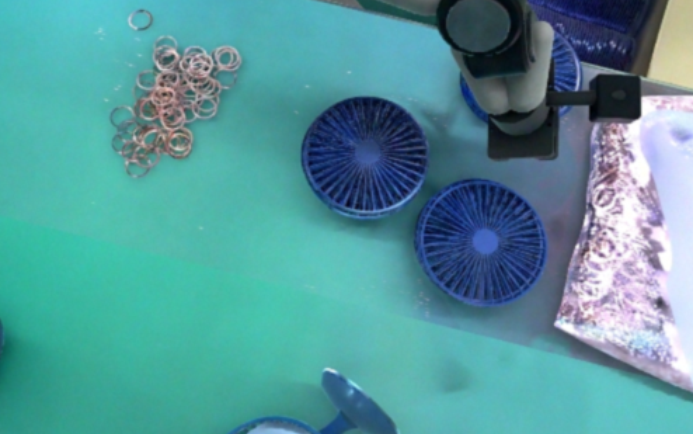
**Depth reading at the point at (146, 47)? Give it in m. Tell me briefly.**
It's about 0.734 m away.

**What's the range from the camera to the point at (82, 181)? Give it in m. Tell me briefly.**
Close to 0.682 m.

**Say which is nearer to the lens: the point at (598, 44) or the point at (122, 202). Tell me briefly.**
The point at (122, 202).

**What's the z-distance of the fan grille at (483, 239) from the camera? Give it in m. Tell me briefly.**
0.615 m from the camera.

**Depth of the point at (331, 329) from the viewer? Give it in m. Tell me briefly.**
Estimated at 0.639 m.

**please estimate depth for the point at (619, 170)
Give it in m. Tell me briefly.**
Estimated at 0.650 m.

